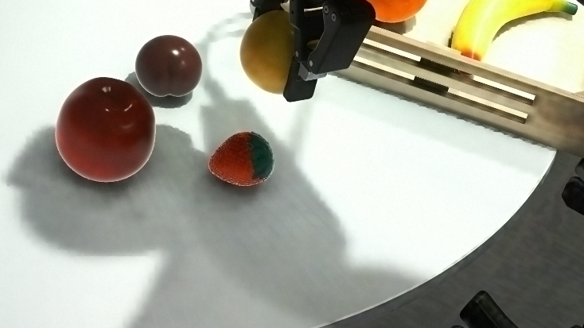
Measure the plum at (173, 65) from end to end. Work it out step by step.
True span: about 5.3 cm
Edges: (135, 65), (201, 65)
Span in pixels = 201 - 135 = 66 px
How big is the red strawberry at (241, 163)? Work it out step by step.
True span: about 4.3 cm
Edges: (225, 181), (265, 140)
Span in pixels = sqrt((265 - 225)^2 + (181 - 140)^2) = 57 px
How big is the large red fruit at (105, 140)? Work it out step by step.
True span: about 7.7 cm
Edges: (105, 77), (105, 181)
Span in pixels = 181 - 77 = 104 px
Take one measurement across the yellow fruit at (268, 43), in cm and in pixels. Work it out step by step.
True span: about 5.5 cm
Edges: (257, 86), (278, 10)
Span in pixels = sqrt((278 - 257)^2 + (86 - 10)^2) = 79 px
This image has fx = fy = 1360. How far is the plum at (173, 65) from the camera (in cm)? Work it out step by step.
Depth = focal length * true span / span in pixels = 1360 * 5.3 / 66 = 109.2 cm
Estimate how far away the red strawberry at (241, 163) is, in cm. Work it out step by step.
Depth = focal length * true span / span in pixels = 1360 * 4.3 / 57 = 102.6 cm
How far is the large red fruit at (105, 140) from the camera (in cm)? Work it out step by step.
Depth = focal length * true span / span in pixels = 1360 * 7.7 / 104 = 100.7 cm
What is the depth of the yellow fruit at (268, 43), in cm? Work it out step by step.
Depth = focal length * true span / span in pixels = 1360 * 5.5 / 79 = 94.7 cm
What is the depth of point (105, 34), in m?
1.156
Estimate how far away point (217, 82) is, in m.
1.129
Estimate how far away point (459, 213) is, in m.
1.053
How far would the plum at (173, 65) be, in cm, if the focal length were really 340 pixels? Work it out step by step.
Depth = focal length * true span / span in pixels = 340 * 5.3 / 66 = 27.3 cm
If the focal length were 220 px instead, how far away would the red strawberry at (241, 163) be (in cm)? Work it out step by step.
Depth = focal length * true span / span in pixels = 220 * 4.3 / 57 = 16.6 cm
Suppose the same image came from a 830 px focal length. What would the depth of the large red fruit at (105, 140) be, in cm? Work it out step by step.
Depth = focal length * true span / span in pixels = 830 * 7.7 / 104 = 61.5 cm
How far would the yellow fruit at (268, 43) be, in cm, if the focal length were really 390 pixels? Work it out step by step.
Depth = focal length * true span / span in pixels = 390 * 5.5 / 79 = 27.2 cm
